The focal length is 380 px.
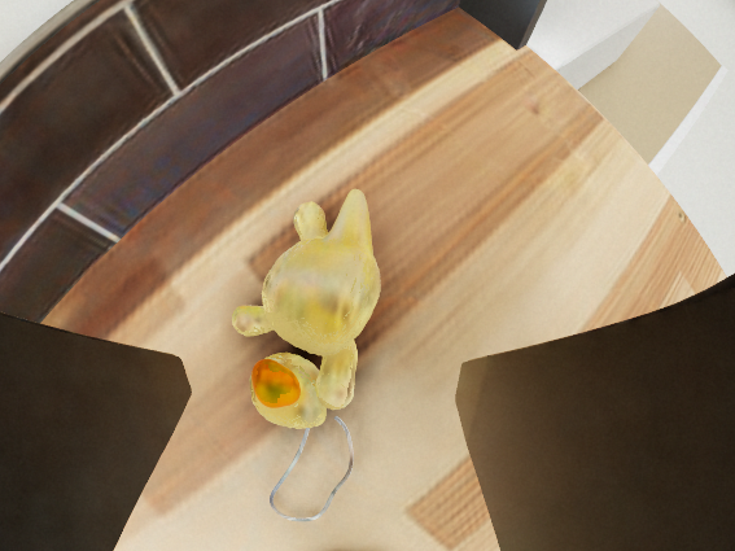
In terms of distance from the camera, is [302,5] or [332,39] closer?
[302,5]

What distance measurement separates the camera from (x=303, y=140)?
0.165 m

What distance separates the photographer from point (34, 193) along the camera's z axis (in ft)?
0.307

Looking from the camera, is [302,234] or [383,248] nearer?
[302,234]

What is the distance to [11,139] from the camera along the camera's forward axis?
0.072 m

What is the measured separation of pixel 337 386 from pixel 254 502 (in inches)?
2.63

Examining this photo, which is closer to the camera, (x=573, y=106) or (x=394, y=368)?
(x=394, y=368)

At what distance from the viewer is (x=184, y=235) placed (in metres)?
0.154

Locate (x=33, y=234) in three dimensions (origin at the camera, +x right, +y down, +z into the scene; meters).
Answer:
(-0.124, -0.014, 0.104)

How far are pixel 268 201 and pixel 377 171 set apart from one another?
0.049 meters

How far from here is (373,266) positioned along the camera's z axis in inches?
4.86

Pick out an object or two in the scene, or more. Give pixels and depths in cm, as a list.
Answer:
- yellow plush toy (324, 276): 11.6 cm

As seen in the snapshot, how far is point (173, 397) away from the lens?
0.246ft

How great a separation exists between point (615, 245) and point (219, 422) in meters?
0.197

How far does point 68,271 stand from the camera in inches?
5.33

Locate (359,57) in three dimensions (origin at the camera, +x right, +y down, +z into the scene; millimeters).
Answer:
(-4, -112, 176)

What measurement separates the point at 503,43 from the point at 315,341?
19.5 centimetres

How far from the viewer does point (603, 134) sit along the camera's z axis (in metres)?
0.177
